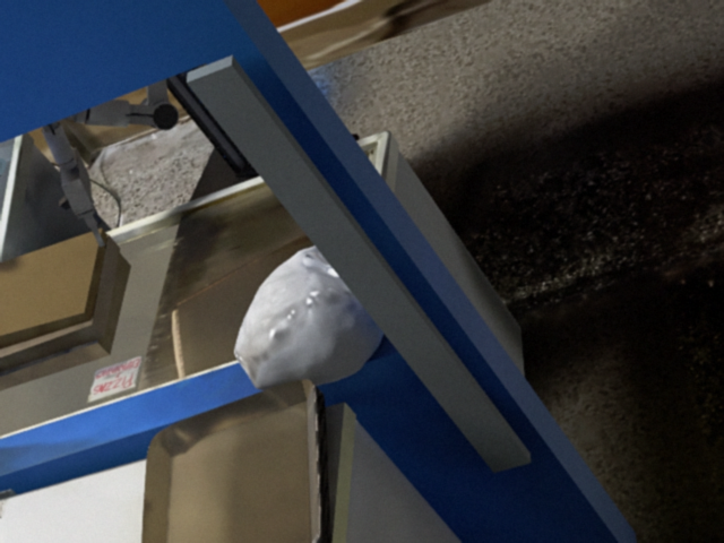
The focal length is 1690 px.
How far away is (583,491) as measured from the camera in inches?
139.93

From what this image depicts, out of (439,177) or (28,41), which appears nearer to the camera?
(28,41)

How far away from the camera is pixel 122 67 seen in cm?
264.8

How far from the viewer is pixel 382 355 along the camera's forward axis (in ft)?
10.51

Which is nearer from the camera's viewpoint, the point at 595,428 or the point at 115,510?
the point at 115,510

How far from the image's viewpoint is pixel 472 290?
4.04 meters

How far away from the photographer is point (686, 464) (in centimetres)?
389.8

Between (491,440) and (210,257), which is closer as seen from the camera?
(491,440)

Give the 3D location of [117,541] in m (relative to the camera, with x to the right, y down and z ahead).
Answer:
(-0.472, 0.520, 3.257)

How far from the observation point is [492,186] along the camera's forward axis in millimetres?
4750

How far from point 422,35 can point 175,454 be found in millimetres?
2374

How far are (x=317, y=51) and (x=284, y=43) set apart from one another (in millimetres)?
2697

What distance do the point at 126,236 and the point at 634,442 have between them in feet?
4.28

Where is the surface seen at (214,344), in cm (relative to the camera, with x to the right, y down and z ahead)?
(-30.9, 15.3, 354.5)

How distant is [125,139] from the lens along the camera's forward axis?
5.71 metres

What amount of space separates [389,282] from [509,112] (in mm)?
2005

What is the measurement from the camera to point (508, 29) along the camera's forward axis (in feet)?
16.82
